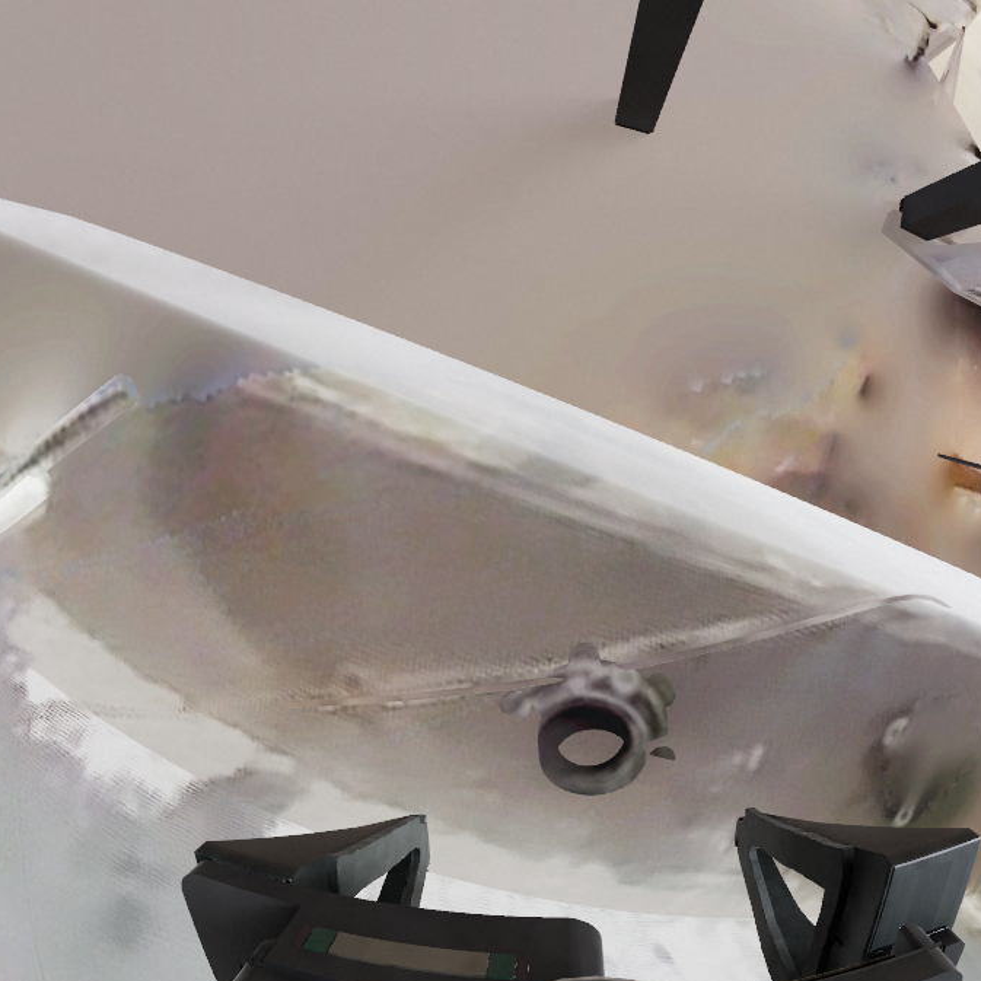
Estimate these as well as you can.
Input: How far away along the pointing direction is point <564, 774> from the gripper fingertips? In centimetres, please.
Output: Approximately 8.7 cm.
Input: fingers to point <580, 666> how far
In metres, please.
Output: 0.095 m away.
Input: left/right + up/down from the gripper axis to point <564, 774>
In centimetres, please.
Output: Go 0.6 cm to the left and 2.2 cm down.
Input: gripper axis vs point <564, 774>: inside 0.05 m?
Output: Yep.
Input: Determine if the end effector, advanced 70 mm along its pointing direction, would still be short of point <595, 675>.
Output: Yep.
